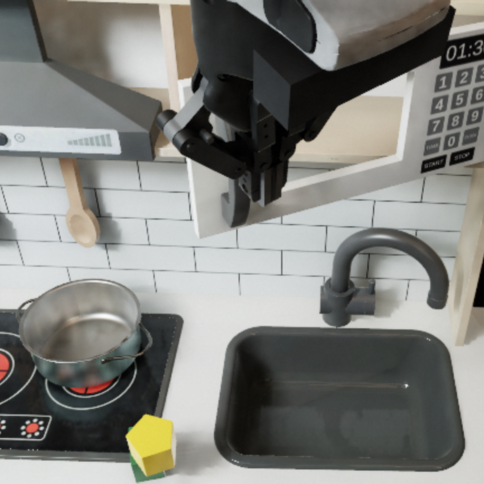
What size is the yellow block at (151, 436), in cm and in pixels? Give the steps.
True size ~ 5.3 cm
Opposite edges: (144, 415), (163, 471)
Apparent size = sqrt((163 - 144)**2 + (471 - 415)**2) = 59 px
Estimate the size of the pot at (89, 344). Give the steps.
True size ~ 11.5 cm
Opposite edges: (32, 358), (139, 304)
Apparent size = sqrt((139 - 32)**2 + (358 - 304)**2) = 120 px
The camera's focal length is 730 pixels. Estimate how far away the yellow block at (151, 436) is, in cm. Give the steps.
Depth = focal length * true size / apparent size = 730 * 5.3 / 59 = 65.6 cm
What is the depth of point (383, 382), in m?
0.839
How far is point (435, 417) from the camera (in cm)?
76.9
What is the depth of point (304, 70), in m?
0.287
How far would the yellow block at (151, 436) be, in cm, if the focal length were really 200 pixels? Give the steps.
Depth = focal length * true size / apparent size = 200 * 5.3 / 59 = 18.0 cm
